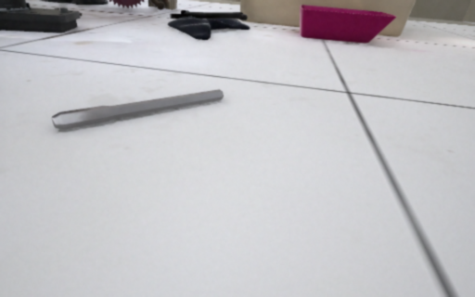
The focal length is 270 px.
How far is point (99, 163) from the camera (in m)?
0.14
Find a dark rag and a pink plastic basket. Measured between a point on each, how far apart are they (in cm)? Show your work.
Dark rag: pixel (190, 23), depth ≈ 50.4 cm
Pink plastic basket: pixel (346, 18), depth ≈ 49.1 cm
Offset in the image plane ≈ 28.4 cm
Depth offset = 50.4 − 49.1 = 1.3 cm
Straight-line distance = √(offset in the image plane² + depth offset²) = √(28.4² + 1.3²) = 28.4 cm
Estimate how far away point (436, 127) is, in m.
0.21
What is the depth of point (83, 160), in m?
0.14
